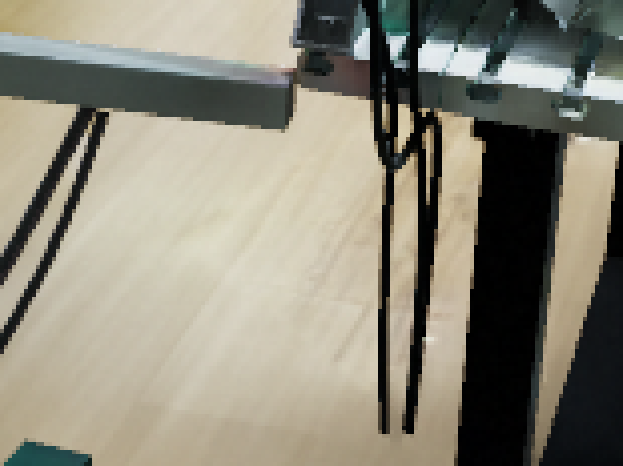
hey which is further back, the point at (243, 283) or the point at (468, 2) The point at (243, 283)
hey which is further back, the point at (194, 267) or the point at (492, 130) The point at (194, 267)
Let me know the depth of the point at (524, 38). 875 millimeters
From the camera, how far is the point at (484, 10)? 904 millimeters
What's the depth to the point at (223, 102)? 881 millimeters
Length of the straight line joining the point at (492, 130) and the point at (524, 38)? 71 millimeters
